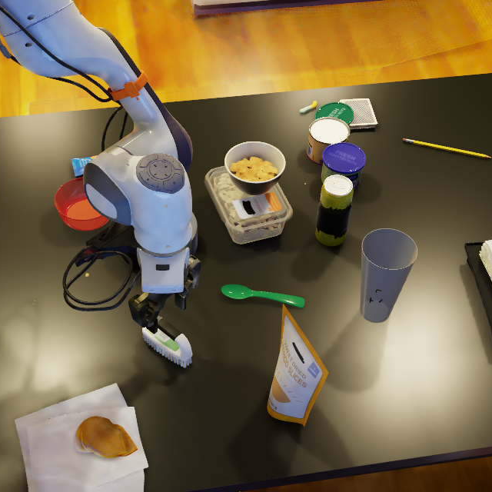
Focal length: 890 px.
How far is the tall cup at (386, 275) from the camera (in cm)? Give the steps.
Real span: about 7.9 cm
Edge pixels: (361, 275), (407, 276)
Span in the image = sqrt((407 - 361)^2 + (276 - 275)^2) = 46 px
Distance from the camera = focal length * real span / span in the image = 890 * 7.9 / 46 = 152.8 cm
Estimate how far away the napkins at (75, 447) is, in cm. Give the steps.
Real span: about 18.9 cm
Edge pixels: (23, 458), (139, 435)
Span in the image = sqrt((139 - 23)^2 + (458 - 435)^2) = 118 px
Distance from the camera = focal length * real span / span in the image = 890 * 18.9 / 118 = 142.6 cm
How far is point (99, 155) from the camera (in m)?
1.320
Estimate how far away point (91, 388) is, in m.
1.518
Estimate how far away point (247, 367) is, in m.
1.550
